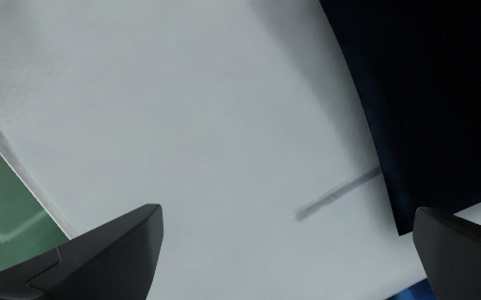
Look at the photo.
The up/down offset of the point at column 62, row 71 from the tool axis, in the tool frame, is 1.4 inches up.
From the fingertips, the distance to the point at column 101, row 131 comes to 3.8 inches.
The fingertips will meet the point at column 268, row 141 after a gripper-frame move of 0.1 inches left, 0.3 inches up and 2.2 inches forward.
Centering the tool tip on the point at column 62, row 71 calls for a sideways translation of 3.5 inches left.
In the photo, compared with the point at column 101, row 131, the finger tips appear lower.
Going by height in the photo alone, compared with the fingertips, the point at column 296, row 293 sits lower.
